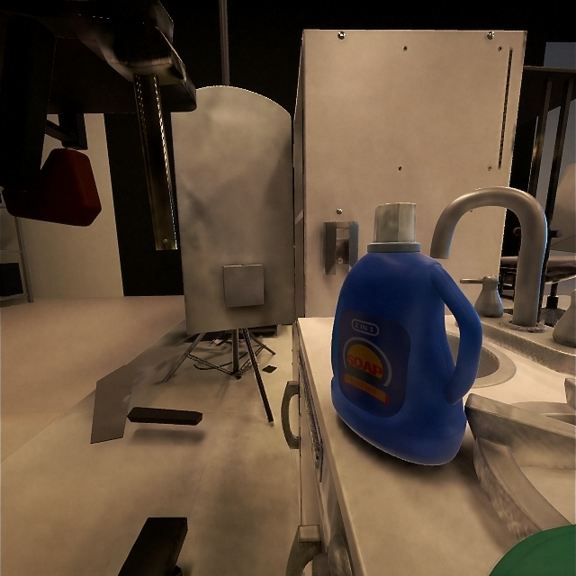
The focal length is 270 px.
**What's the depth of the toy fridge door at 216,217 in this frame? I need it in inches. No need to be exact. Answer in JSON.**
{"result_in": 23}

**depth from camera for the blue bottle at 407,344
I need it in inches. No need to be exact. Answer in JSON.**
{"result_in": 5}

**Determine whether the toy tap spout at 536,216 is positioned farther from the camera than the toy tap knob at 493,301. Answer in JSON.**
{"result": false}

